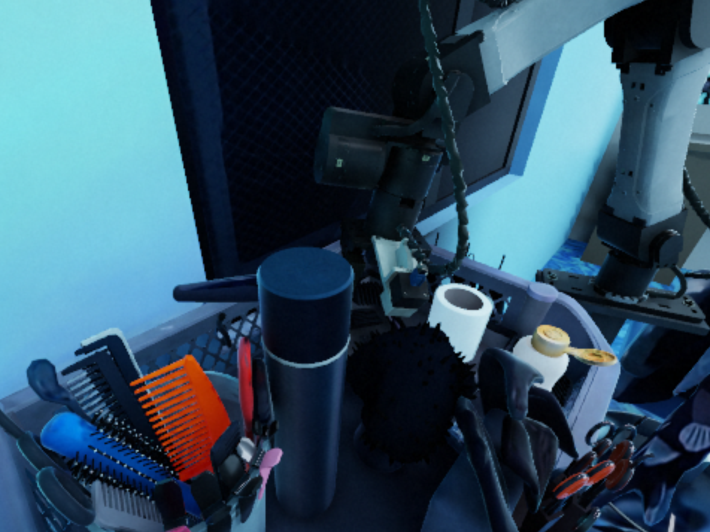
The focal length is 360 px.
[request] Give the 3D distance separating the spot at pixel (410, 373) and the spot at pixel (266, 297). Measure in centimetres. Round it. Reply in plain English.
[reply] Somewhere around 14cm.
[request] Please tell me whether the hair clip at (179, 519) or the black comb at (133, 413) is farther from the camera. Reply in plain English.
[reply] The black comb is further away.
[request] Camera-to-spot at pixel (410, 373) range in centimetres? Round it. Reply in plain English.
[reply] About 27cm.
